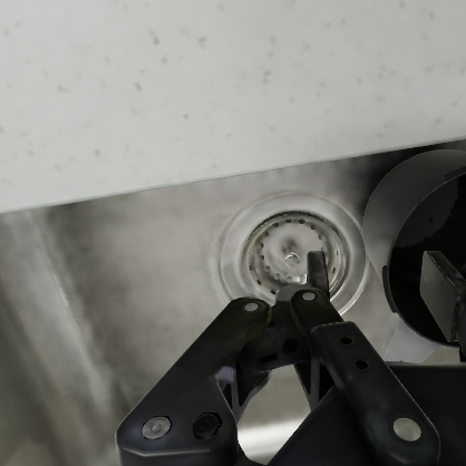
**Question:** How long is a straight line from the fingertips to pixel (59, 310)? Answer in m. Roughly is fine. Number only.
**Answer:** 0.24

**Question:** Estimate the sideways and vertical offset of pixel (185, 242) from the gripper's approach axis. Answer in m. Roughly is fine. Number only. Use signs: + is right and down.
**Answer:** -0.12, 0.03

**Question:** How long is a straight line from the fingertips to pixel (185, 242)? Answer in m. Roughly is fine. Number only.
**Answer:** 0.16

